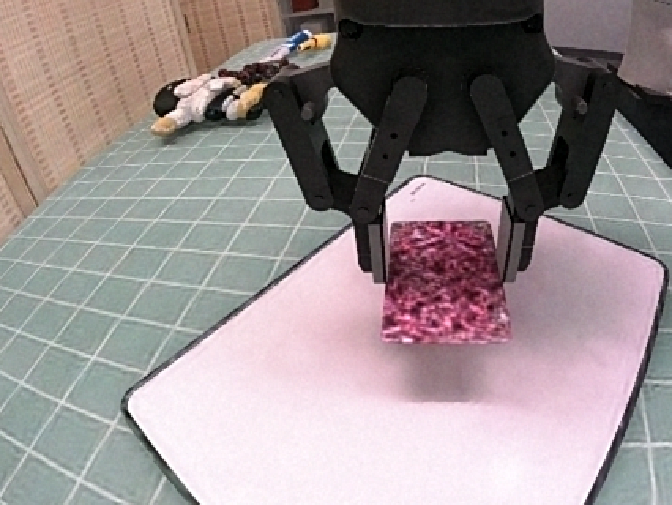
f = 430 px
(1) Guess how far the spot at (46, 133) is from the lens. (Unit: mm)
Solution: 472 mm
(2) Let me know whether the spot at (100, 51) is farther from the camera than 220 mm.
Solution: yes
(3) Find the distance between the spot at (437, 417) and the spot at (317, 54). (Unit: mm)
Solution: 793 mm
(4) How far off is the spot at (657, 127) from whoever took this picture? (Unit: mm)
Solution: 520 mm
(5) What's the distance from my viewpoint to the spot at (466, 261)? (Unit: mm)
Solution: 209 mm
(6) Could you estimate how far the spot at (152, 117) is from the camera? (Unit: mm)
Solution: 640 mm
